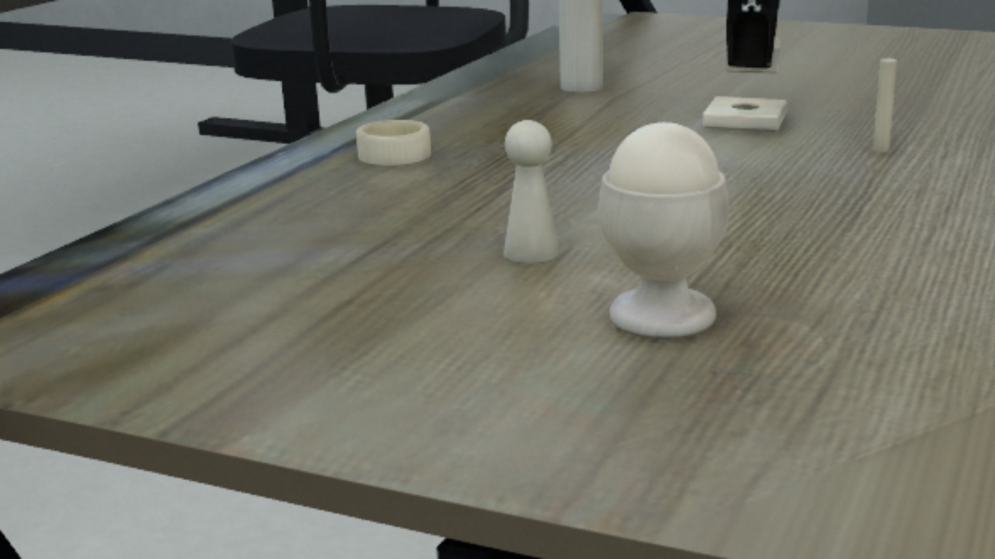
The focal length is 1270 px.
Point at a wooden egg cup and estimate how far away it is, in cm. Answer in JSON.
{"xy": [676, 225], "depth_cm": 45.4}
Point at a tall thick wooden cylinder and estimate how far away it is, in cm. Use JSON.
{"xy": [578, 0], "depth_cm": 82.2}
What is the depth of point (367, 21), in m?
2.448
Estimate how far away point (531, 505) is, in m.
0.370
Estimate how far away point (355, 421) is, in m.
0.419
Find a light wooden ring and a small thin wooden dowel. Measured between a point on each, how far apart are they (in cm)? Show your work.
Light wooden ring: pixel (399, 147), depth ~ 68.8 cm
Small thin wooden dowel: pixel (891, 66), depth ~ 68.7 cm
Offset across the image ~ 27.1 cm
Depth offset = 68.8 - 68.7 = 0.1 cm
Total distance = sqrt(offset across the image**2 + depth offset**2) = sqrt(27.1**2 + 0.1**2) = 27.1 cm
